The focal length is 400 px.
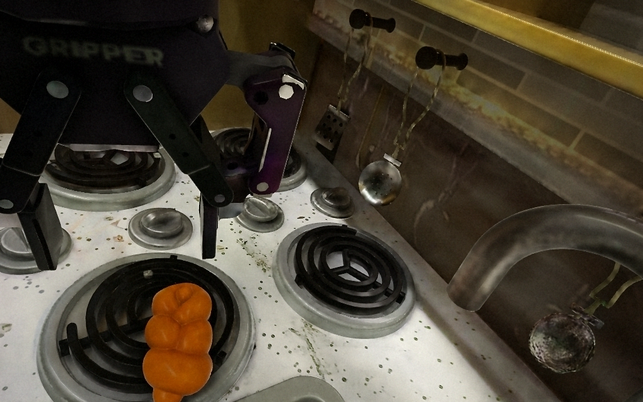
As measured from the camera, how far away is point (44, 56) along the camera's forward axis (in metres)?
0.12

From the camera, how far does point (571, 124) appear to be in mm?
269

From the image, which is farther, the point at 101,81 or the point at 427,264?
the point at 427,264

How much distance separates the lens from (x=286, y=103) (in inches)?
6.01

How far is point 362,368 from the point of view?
295mm

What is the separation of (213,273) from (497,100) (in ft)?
0.86

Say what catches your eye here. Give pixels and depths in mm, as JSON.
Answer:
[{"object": "hob knob", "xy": [260, 208], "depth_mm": 397}, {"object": "round metal disc", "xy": [560, 344], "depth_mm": 264}, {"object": "hanging perforated plate", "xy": [332, 110], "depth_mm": 425}, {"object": "orange toy", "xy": [174, 367], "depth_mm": 217}, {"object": "tap spout", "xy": [618, 231], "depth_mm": 148}]

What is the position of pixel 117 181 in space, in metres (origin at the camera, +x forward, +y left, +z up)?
(0.361, 0.186, 0.018)

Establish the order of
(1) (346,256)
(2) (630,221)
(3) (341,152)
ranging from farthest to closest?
(3) (341,152) > (1) (346,256) > (2) (630,221)

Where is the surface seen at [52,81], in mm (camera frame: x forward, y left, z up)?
(122, 83, 37)

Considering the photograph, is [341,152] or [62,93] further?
[341,152]

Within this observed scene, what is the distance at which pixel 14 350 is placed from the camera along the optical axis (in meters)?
0.24

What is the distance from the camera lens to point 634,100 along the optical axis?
0.784ft

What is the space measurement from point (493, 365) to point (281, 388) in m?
0.18

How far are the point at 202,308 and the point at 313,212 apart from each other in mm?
205

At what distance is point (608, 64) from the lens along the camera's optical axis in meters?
0.14

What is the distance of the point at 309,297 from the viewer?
0.32 meters

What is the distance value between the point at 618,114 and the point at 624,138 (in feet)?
0.05
